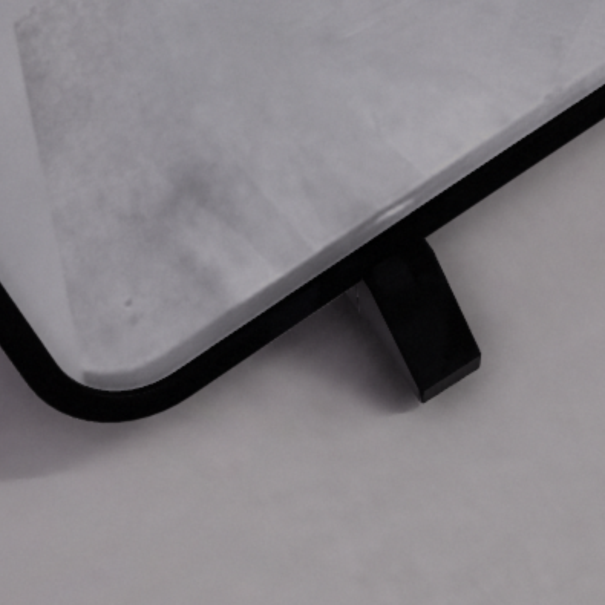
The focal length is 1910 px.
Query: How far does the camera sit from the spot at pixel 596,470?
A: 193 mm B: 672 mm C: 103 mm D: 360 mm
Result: D
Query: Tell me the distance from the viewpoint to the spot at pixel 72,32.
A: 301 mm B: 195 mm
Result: A
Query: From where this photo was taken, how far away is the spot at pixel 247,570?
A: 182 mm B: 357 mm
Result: B
